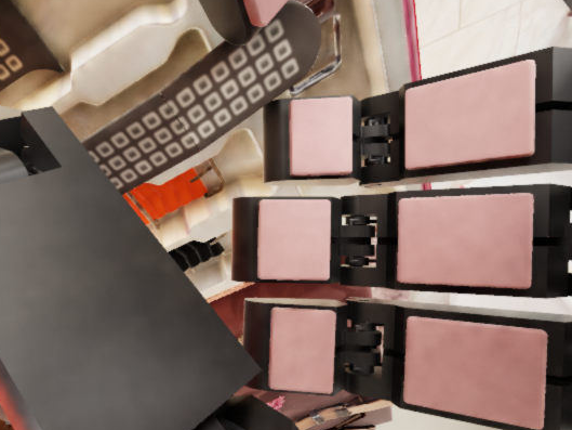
Query: Estimate depth: the spot at 398,118. In meters, please. Just the number.
Result: 0.145
Query: Find the distance between the spot at 153,174 and the camera. In meters, please. Just the number.
Result: 0.136
Query: How much more depth does the spot at 562,183 have than the spot at 317,236 (meters)? Just the number.
Result: 1.710
